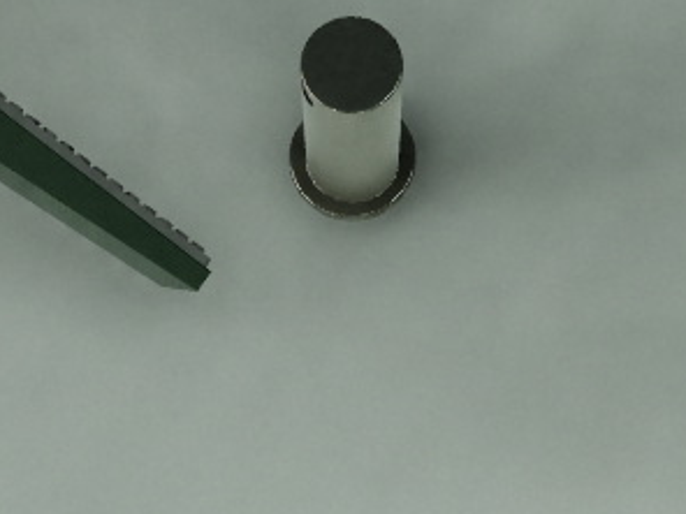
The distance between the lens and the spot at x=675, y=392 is 0.56 m.
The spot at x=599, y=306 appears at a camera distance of 0.56 m.
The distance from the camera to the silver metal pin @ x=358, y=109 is 0.50 m.
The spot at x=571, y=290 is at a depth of 0.56 m.
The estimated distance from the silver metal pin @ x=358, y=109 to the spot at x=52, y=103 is 0.10 m.
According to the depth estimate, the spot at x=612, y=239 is 0.56 m from the camera.
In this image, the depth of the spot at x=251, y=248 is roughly 0.56 m.
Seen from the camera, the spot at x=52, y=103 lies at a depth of 0.57 m.
